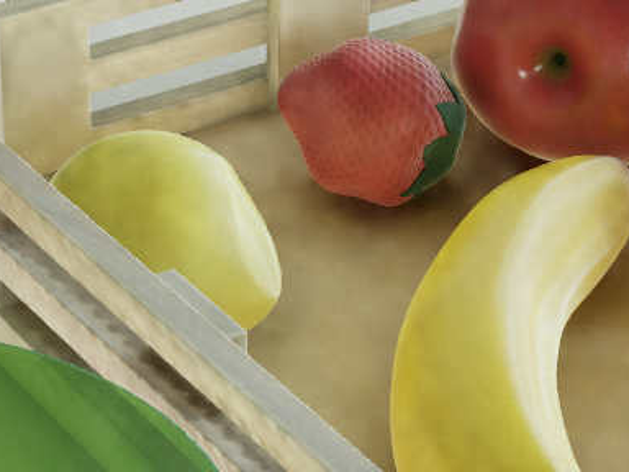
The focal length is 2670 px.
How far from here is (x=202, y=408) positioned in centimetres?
56.8

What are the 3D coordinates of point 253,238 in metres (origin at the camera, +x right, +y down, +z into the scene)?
(-0.015, 0.001, 0.638)

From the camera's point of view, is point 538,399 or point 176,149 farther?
point 176,149

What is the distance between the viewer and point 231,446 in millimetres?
556

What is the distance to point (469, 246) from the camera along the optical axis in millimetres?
614

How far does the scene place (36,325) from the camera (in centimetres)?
63.3

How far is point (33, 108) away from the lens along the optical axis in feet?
2.31

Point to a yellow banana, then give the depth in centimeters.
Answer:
(561, 241), 62.6 centimeters

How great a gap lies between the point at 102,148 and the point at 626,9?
14.4 centimetres

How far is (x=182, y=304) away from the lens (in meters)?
0.57

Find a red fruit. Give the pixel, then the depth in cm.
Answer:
(389, 146), 68.2 cm

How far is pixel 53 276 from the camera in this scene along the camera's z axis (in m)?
0.61

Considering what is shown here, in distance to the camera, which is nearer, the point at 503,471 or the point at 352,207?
the point at 503,471

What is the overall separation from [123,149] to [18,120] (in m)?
0.07

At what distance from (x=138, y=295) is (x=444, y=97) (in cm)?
14.6

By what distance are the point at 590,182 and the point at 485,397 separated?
0.350 ft

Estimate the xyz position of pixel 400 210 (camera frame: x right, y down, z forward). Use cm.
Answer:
(2.3, -0.7, 70.2)

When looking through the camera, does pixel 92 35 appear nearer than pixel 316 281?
No

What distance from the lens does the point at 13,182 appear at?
61.1cm
